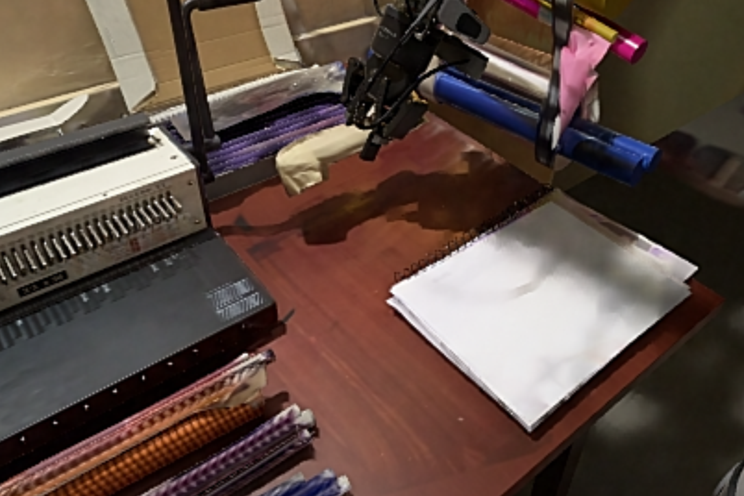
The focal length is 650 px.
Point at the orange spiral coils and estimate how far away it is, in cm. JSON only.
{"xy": [89, 469], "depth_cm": 51.2}
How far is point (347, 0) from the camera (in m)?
1.208
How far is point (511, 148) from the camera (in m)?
1.328
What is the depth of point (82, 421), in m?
0.575
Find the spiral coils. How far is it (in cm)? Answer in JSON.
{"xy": [287, 430], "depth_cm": 57.2}
